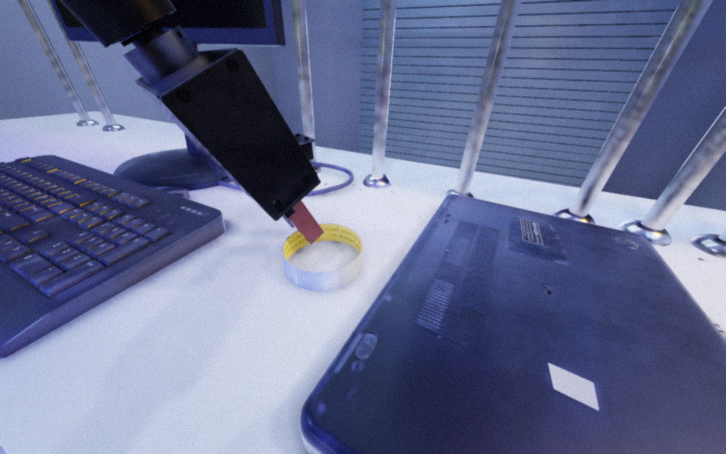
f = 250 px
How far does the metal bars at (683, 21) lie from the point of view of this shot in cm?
23.3 centimeters

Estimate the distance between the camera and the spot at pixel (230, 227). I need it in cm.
31.7 centimeters

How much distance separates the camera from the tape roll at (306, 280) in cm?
22.4 centimeters

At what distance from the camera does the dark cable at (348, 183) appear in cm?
41.8 centimeters

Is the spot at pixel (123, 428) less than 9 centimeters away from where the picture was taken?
no

